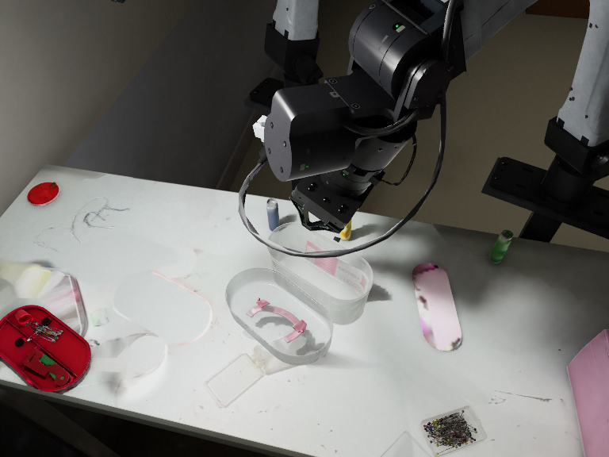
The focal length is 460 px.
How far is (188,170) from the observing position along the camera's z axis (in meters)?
1.456

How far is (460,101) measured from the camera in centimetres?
216.9

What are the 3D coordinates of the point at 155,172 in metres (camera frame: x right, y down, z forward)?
(-0.405, -0.152, 1.255)

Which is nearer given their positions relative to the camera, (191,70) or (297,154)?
(297,154)

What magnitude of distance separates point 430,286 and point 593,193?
0.303 m

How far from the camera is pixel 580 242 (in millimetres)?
1639

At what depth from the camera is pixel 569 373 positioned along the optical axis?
538 millimetres

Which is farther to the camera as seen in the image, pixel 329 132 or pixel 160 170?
pixel 160 170

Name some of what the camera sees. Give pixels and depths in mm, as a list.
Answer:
- pink oval slab (432, 297): 610 mm
- clear plastic container (282, 302): 581 mm
- round red disc (37, 195): 740 mm
- red oval tray (65, 349): 575 mm

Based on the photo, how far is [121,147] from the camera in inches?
42.41

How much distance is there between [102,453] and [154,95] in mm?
868

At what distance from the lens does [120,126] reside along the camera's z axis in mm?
1061

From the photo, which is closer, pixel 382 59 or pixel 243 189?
pixel 382 59

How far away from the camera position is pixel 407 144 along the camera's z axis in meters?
1.986

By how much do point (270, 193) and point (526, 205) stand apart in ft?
4.003

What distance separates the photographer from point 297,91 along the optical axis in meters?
0.361

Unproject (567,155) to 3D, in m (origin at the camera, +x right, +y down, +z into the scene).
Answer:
(0.344, -0.096, 0.603)

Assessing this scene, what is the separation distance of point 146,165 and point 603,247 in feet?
5.065
